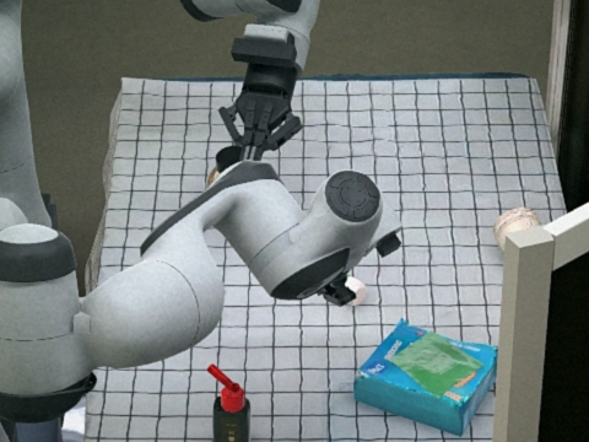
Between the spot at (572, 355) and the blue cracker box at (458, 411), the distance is 1.2 m.
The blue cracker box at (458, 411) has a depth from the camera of 2.7 m.
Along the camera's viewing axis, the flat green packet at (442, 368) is 2.7 m out.
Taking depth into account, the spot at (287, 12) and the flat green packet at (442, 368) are 0.6 m apart.
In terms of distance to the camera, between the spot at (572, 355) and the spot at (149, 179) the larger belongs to the spot at (149, 179).
